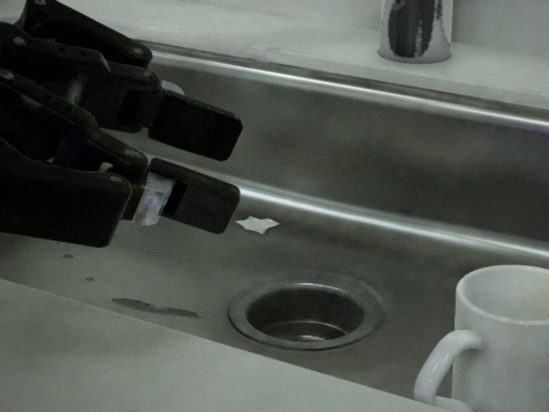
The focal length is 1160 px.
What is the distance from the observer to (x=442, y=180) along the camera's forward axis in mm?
905

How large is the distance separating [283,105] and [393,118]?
0.319 feet

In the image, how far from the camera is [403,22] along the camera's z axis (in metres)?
0.913

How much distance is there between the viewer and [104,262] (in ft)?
2.985

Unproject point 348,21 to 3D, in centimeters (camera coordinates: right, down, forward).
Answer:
(6.5, -16.2, 102.2)

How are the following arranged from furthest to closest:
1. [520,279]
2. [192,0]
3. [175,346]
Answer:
[192,0] → [520,279] → [175,346]

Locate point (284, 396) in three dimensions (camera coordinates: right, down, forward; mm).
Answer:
(4, 79, 485)

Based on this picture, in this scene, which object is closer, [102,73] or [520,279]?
[102,73]

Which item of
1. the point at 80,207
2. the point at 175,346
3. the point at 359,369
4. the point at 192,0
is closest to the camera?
the point at 80,207

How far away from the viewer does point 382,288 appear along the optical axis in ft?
2.911

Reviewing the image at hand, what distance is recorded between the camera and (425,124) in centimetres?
89.7

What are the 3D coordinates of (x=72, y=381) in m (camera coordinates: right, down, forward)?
(-0.085, 0.074, 0.495)

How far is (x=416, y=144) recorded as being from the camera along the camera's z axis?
2.970 feet

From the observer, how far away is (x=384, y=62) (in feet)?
3.031

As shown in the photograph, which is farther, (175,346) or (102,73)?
(175,346)

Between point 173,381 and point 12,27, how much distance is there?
16.2cm

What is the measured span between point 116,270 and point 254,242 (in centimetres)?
11.7

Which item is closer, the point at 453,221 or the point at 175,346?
the point at 175,346

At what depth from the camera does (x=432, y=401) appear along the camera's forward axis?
63.2cm

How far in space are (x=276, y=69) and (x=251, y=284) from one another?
0.183 m

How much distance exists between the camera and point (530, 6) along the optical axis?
937 millimetres

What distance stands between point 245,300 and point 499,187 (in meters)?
0.212

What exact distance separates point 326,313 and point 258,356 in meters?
0.392
